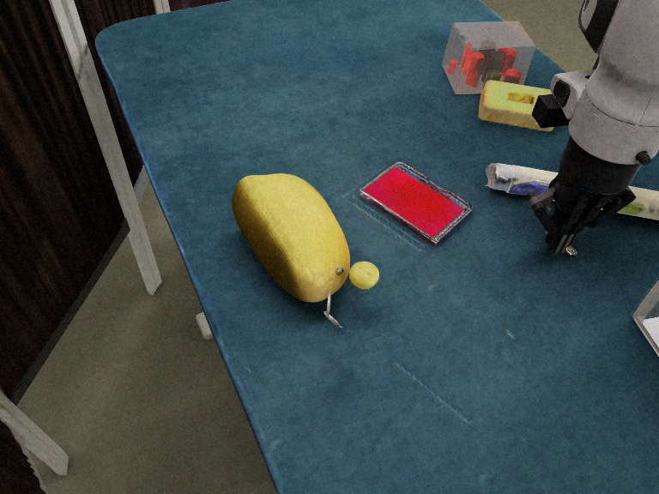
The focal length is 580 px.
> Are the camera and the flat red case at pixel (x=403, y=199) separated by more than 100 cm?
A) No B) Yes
A)
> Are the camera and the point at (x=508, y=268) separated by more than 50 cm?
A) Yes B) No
A)
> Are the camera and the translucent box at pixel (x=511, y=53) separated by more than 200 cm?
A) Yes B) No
B)
